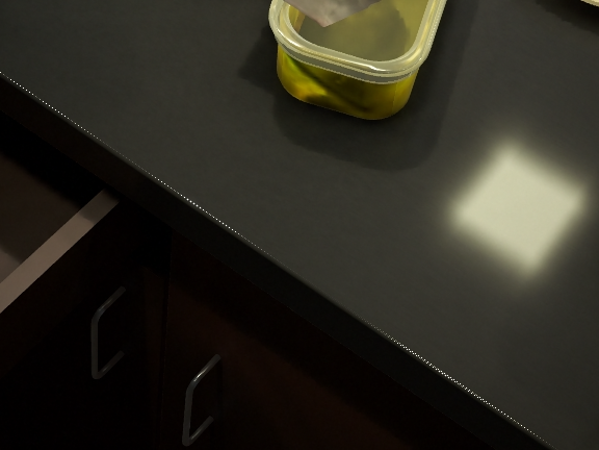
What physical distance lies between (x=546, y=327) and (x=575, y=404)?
0.057 meters

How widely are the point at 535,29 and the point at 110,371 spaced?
467mm

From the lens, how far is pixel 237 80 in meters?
1.161

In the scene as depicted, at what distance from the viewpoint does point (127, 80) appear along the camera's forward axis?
1.152 meters

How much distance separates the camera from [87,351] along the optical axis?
55.64 inches

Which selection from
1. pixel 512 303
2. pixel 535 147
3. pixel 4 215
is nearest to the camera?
pixel 512 303

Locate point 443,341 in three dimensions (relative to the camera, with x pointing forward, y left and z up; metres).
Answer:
(1.052, -0.091, -0.073)

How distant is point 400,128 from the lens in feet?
3.774

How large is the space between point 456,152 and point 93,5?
0.279m

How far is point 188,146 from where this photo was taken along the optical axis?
1123 mm

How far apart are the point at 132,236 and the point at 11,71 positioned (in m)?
0.155

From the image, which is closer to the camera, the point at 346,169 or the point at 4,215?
the point at 346,169

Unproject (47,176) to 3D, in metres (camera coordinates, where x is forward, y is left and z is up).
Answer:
(1.257, 0.190, 0.036)

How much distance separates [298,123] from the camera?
3.754ft

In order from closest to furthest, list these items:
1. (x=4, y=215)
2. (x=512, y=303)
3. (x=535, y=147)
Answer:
(x=512, y=303), (x=535, y=147), (x=4, y=215)

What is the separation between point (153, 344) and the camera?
52.17 inches

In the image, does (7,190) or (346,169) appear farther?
(7,190)

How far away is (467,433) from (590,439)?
11.4 cm

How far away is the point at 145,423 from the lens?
4.709 ft

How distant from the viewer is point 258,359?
123.1cm

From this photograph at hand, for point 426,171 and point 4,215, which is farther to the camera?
point 4,215

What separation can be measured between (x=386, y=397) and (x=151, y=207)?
0.681 ft

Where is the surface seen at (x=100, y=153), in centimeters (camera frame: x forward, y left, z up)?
(112.5, 13.4, 4.8)
